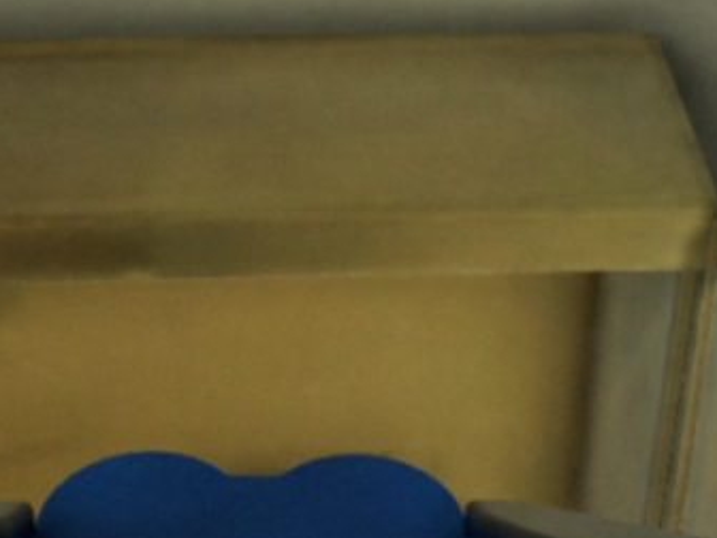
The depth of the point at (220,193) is 20.9 cm.
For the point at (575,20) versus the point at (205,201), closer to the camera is the point at (205,201).
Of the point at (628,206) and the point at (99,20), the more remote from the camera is the point at (99,20).
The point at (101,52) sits 23.5 cm from the camera.
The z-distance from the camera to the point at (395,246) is 20.7 cm.
